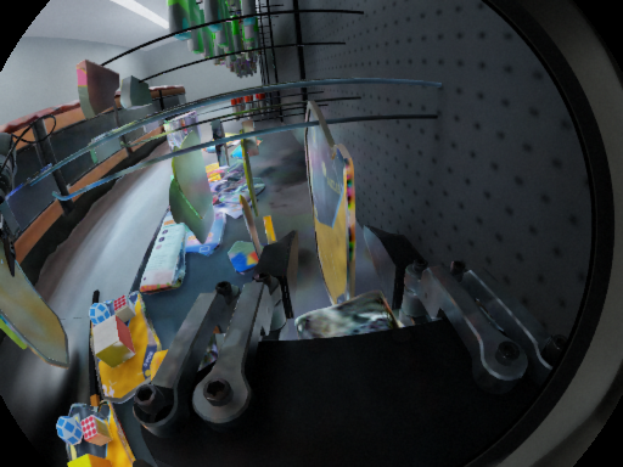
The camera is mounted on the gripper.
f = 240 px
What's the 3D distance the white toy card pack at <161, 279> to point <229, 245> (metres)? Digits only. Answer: 0.157
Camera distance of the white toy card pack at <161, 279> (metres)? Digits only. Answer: 0.375
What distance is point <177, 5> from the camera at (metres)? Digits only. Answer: 0.317
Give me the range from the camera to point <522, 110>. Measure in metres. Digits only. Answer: 0.100
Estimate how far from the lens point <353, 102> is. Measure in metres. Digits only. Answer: 0.370
